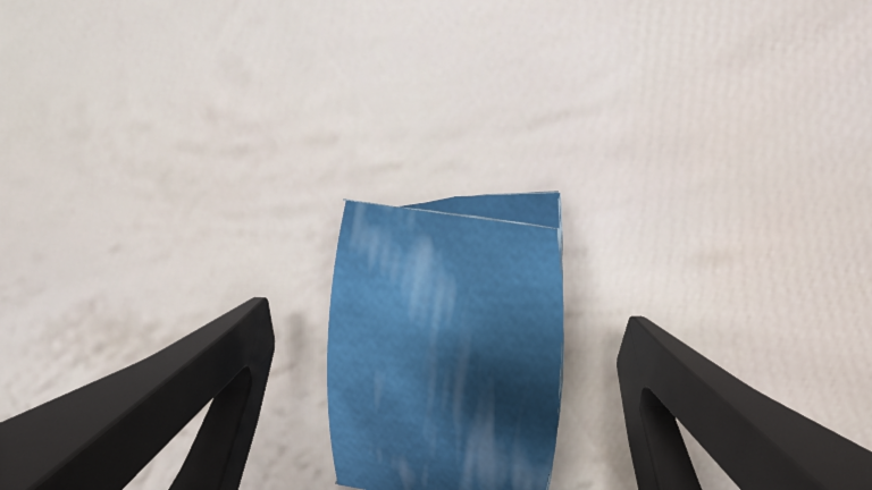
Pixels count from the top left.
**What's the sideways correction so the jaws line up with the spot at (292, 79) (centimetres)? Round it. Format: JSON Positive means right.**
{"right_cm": -4}

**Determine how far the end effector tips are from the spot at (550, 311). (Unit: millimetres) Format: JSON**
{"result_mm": 24}

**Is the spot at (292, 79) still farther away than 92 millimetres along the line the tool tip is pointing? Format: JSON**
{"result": false}

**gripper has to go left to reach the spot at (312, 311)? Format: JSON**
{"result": true}

